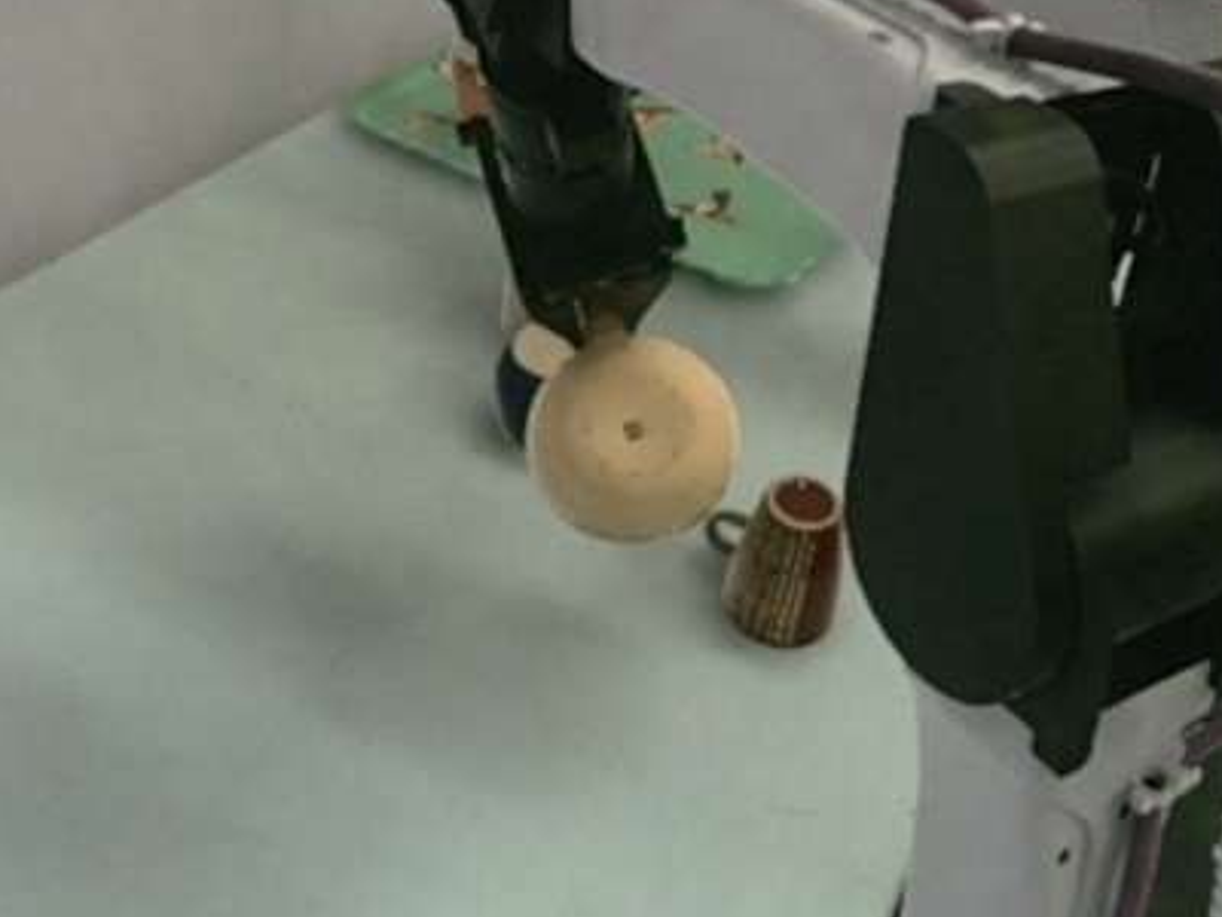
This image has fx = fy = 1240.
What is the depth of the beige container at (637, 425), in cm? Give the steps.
True size ≈ 10.0 cm
Edge pixels: (593, 537), (672, 342)
Apparent size = √((672 − 593)² + (537 − 342)²) = 210 px
Depth = focal length × true size ÷ apparent size = 1240 × 10.0 ÷ 210 = 59.0 cm
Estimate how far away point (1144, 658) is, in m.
0.291
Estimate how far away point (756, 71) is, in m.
0.321
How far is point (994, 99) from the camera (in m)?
0.245
